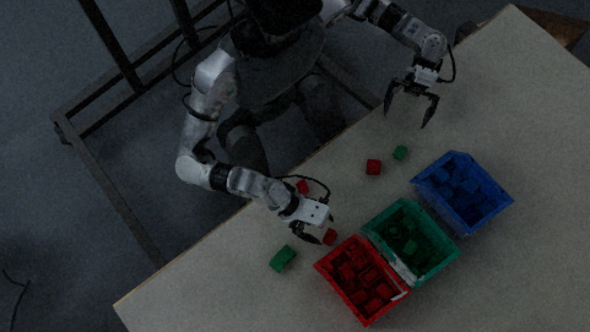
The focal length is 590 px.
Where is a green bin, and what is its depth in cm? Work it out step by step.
Position in the image: (436, 238)
Edges: (384, 209), (436, 272)
Size in pixels = √((436 − 384)² + (272 − 209)²) = 82 px
Actual size ≈ 18.0 cm
Distance = focal length × actual size / size in pixels = 590 × 18.0 / 82 = 129.5 cm
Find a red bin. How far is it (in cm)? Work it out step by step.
Position in the image: (319, 267)
Edges: (335, 248), (387, 310)
Size in pixels = √((387 − 335)² + (310 − 248)²) = 81 px
Actual size ≈ 17.7 cm
Distance = focal length × actual size / size in pixels = 590 × 17.7 / 81 = 128.9 cm
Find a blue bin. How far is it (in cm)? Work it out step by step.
Position in the image: (472, 167)
Edges: (435, 211), (486, 171)
Size in pixels = √((486 − 435)² + (211 − 171)²) = 65 px
Actual size ≈ 13.4 cm
Distance = focal length × actual size / size in pixels = 590 × 13.4 / 65 = 121.6 cm
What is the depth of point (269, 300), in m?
1.32
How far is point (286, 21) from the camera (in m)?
0.97
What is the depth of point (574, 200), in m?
1.28
